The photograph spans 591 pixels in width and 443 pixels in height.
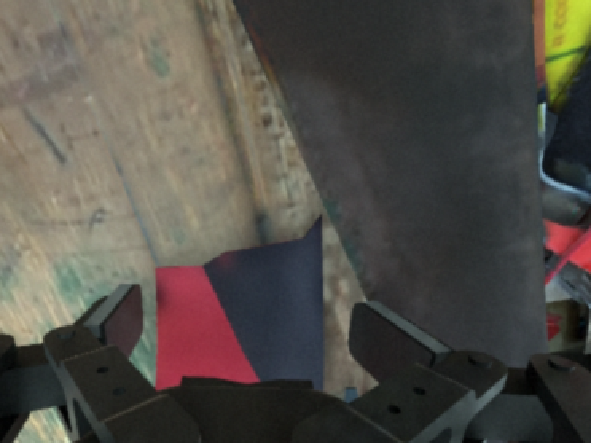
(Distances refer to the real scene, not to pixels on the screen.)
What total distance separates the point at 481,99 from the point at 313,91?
0.172ft

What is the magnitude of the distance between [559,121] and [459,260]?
0.295ft

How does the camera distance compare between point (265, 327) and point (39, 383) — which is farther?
point (265, 327)

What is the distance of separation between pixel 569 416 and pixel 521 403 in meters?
0.015

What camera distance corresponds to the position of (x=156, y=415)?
0.182 feet

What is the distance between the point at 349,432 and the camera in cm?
5.7

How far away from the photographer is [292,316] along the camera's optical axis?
0.505 feet

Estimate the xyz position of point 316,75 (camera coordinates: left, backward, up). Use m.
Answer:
(-0.004, -0.126, 0.044)

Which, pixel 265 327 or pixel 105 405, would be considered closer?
pixel 105 405

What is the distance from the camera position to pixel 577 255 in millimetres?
201

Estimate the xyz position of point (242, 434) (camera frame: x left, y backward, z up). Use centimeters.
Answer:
(1.0, -6.4, -4.1)

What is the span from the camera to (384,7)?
0.412 ft

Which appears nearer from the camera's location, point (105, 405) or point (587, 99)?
point (105, 405)

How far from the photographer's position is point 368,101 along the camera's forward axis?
5.06 inches

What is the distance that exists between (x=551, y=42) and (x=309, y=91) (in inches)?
4.55

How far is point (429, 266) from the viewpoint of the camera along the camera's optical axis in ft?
0.456

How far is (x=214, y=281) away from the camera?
0.481 feet
